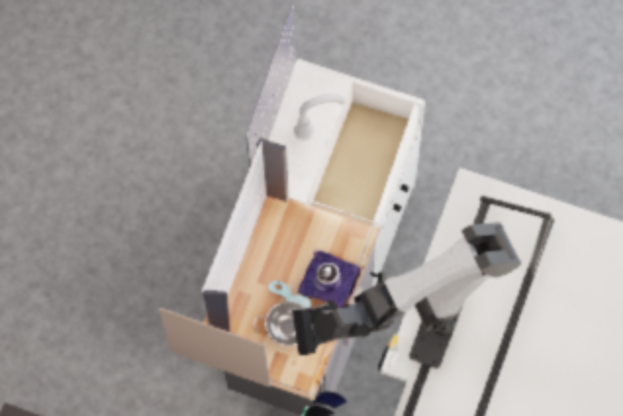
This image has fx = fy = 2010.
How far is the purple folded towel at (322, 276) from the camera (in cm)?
434.2
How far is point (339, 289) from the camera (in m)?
4.274
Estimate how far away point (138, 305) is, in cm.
486.2
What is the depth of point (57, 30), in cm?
508.4
